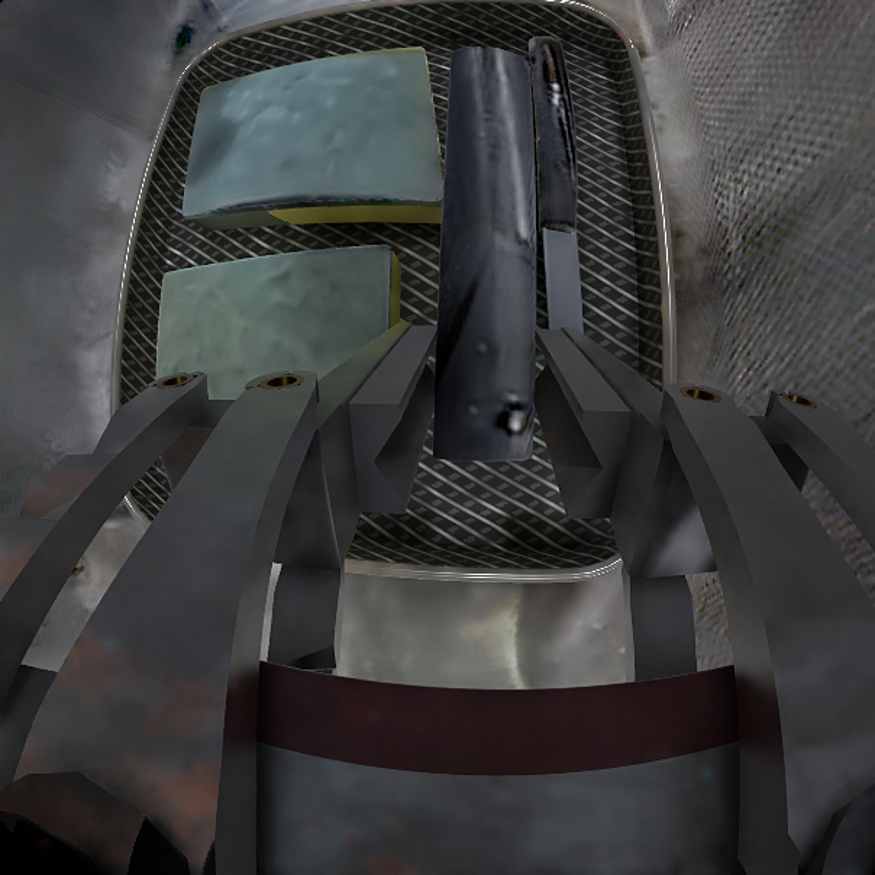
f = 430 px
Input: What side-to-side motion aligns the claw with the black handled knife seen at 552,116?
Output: Right by 2.8cm.
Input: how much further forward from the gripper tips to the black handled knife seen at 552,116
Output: 6.3cm.
